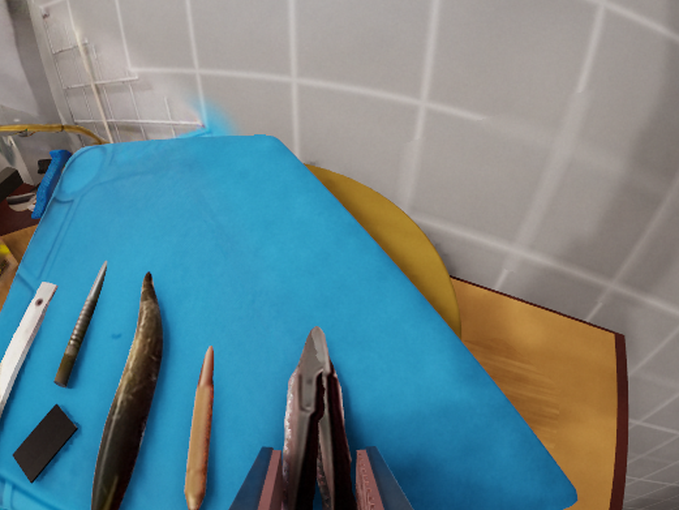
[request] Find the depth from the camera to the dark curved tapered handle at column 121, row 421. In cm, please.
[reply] About 12.2 cm.
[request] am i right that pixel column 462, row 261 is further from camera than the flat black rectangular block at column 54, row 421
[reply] Yes.
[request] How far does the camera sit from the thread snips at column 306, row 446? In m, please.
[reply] About 0.120 m.
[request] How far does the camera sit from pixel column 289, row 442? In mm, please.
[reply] About 121 mm.
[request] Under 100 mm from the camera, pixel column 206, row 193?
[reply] No.
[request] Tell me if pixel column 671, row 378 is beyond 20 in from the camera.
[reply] No.
